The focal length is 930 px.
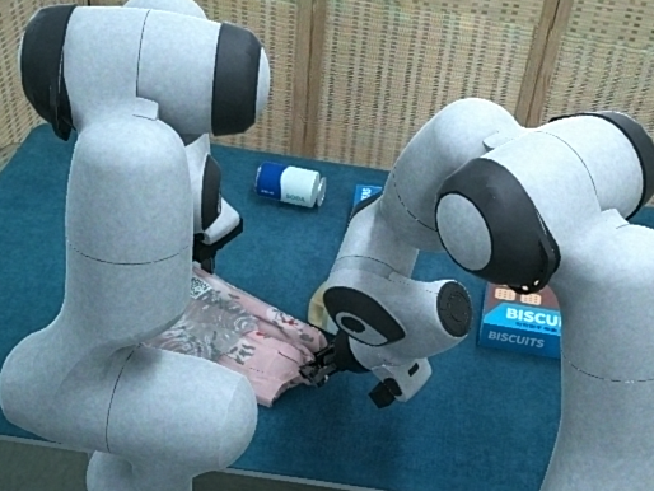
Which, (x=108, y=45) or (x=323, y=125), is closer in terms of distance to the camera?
(x=108, y=45)

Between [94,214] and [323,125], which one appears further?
[323,125]

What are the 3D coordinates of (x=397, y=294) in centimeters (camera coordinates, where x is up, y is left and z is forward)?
(-5.8, -8.4, 110.4)

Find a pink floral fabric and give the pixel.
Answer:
(269, 372)

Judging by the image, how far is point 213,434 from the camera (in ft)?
2.90

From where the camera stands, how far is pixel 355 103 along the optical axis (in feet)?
6.98

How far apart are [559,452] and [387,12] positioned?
1.33 metres

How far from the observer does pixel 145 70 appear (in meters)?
0.80

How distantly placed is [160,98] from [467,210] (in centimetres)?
28.4

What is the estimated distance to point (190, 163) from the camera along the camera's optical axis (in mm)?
1208

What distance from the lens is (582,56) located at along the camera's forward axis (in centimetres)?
194.8

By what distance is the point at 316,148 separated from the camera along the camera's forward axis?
2.23m

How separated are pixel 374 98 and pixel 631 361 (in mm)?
1449

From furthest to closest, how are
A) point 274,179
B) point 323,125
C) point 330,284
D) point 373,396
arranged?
point 323,125, point 274,179, point 373,396, point 330,284

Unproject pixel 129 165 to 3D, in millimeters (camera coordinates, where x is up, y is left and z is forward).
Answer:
(65, 160, 766)

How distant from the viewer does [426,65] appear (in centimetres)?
203.0

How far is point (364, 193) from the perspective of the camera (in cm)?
166.6

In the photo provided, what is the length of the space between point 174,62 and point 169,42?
0.061 feet
